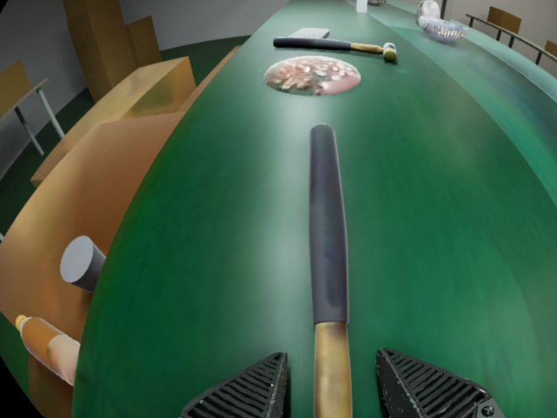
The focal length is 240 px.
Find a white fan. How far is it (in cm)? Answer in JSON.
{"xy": [432, 16], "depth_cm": 59.0}
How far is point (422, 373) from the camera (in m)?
0.064
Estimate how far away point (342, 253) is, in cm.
11.7
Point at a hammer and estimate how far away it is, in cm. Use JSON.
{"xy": [287, 42], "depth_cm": 39.8}
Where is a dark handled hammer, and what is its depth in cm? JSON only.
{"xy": [338, 384], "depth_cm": 7.4}
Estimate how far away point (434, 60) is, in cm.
40.7
